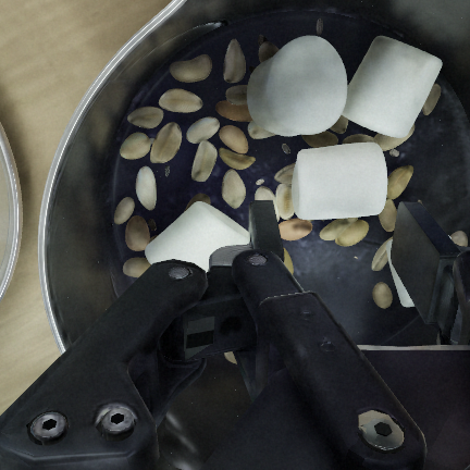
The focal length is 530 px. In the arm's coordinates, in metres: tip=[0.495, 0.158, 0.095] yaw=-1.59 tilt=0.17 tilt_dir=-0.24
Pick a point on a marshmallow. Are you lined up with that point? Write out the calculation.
Marshmallow: at (348, 187)
Spot straight below the gripper: (319, 211)
Error right in the picture ≈ 0.009 m
Error up in the picture ≈ 0.009 m
Picture right, in the arm's axes = (cos(yaw), sin(yaw)) = (cos(-1.59), sin(-1.59)) = (-0.019, -1.000)
Picture up, in the arm's axes = (-sin(yaw), cos(yaw)) = (1.000, -0.019)
Move = error right · picture right + error up · picture up = 0.009 · (-0.019, -1.000) + 0.009 · (1.000, -0.019) = (0.009, -0.009) m
Goal = tip + move = (0.495, 0.158) + (0.009, -0.009) = (0.504, 0.149) m
Distance to move = √(0.009² + (-0.009)²) = 0.013 m
Lined up (within 0.02 m)? 0.013 < 0.02, so yes
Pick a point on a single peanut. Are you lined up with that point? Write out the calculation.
Single peanut: at (136, 141)
Spot straight below the gripper: (319, 211)
Error right in the picture ≈ -0.067 m
Error up in the picture ≈ 0.021 m
Picture right, in the arm's axes = (cos(yaw), sin(yaw)) = (cos(-1.59), sin(-1.59)) = (-0.019, -1.000)
Picture up, in the arm's axes = (-sin(yaw), cos(yaw)) = (1.000, -0.019)
Move = error right · picture right + error up · picture up = -0.067 · (-0.019, -1.000) + 0.021 · (1.000, -0.019) = (0.022, 0.067) m
Goal = tip + move = (0.495, 0.158) + (0.022, 0.067) = (0.517, 0.225) m
Distance to move = √(0.022² + 0.067²) = 0.071 m
Lined up (within 0.02 m)? 0.071 ≥ 0.02, so no
